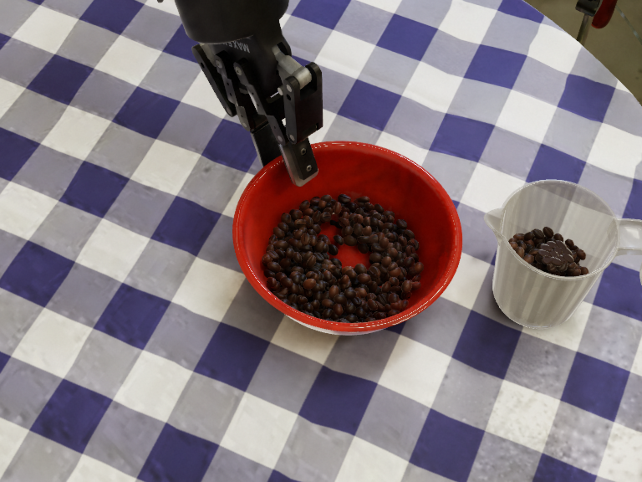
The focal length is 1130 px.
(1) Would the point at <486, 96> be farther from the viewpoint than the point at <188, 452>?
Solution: Yep.
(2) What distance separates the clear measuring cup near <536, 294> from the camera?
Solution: Approximately 78.2 cm.
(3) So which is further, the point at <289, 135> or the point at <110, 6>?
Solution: The point at <110, 6>.
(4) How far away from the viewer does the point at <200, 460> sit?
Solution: Approximately 76.0 cm.
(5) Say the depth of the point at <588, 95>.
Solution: Approximately 96.0 cm.
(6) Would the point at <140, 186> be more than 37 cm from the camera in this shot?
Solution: Yep.
